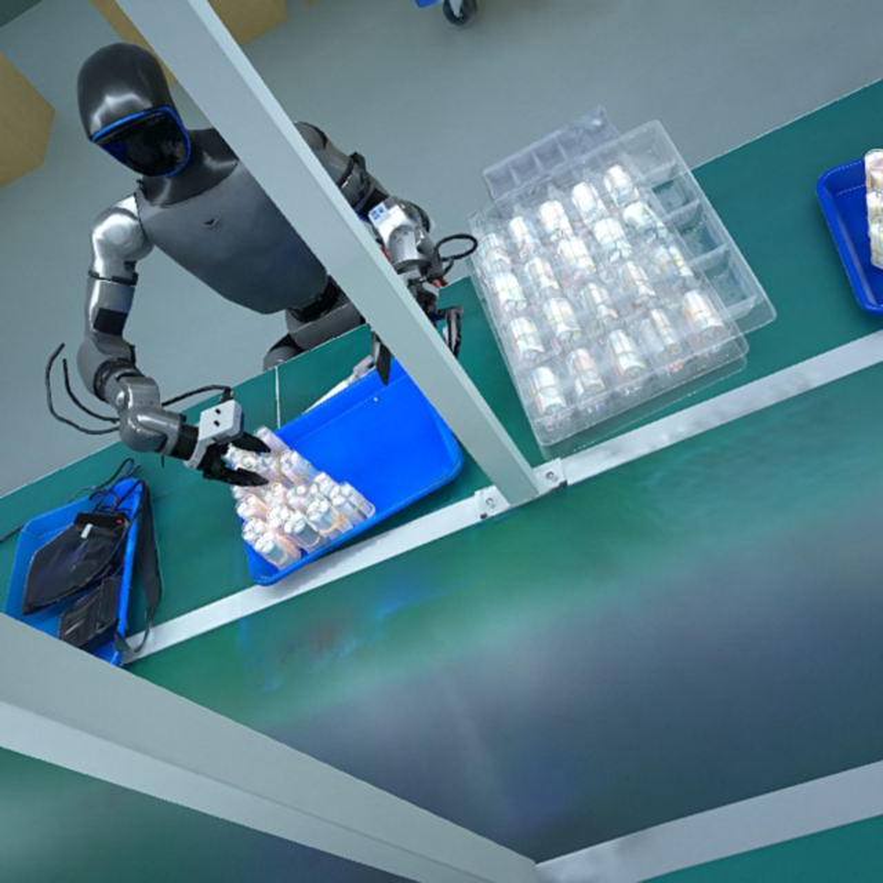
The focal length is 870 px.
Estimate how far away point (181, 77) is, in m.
0.609
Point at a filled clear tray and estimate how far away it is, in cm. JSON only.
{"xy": [555, 429], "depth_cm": 106.7}
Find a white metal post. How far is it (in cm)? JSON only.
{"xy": [181, 24], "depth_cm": 58.2}
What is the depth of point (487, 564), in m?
1.071
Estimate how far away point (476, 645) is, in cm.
101.9
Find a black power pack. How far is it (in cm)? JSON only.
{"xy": [101, 613], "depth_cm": 124.7}
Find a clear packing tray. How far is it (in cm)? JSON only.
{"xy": [660, 320], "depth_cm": 103.2}
